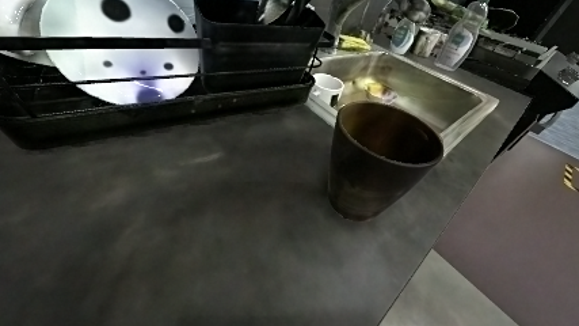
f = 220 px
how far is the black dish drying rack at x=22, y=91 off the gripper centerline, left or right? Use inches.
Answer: left 13.6 in
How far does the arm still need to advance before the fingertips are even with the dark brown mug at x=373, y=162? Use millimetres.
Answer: 35 mm
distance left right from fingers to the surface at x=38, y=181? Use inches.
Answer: left 10.5 in
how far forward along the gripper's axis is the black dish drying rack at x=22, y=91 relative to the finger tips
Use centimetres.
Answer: 12.3 cm
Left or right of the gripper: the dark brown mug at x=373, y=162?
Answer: right
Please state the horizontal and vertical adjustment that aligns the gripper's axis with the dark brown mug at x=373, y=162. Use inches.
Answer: right 1.6 in, up 3.7 in
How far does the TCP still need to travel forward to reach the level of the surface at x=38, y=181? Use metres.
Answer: 0.077 m
